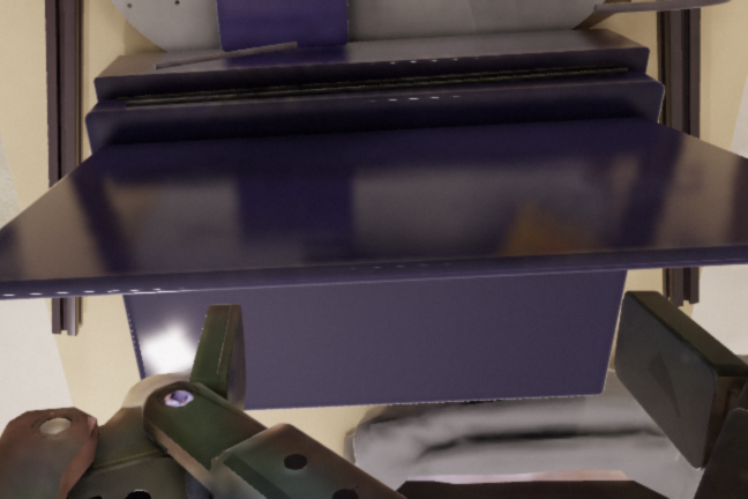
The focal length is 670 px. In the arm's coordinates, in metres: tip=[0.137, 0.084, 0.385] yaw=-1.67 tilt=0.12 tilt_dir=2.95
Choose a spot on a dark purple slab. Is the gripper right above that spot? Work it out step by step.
Dark purple slab: pixel (501, 253)
Spot straight below the gripper: (338, 34)
Offset right in the picture ≈ 0.049 m
Offset up in the picture ≈ -0.034 m
Picture right, in the arm's axes = (cos(yaw), sin(yaw)) = (cos(-1.67), sin(-1.67)) = (-0.099, -0.995)
Picture up, in the arm's axes = (-sin(yaw), cos(yaw)) = (0.995, -0.099)
Move = offset right × picture right + offset up × picture up = 0.049 × (-0.099, -0.995) + (-0.034) × (0.995, -0.099) = (-0.039, -0.045) m
Target = tip + move = (0.137, 0.084) + (-0.039, -0.045) = (0.098, 0.039) m
Distance to move = √((-0.039)² + (-0.045)²) = 0.060 m
Lined up (within 0.02 m)? 0.060 ≥ 0.02, so no
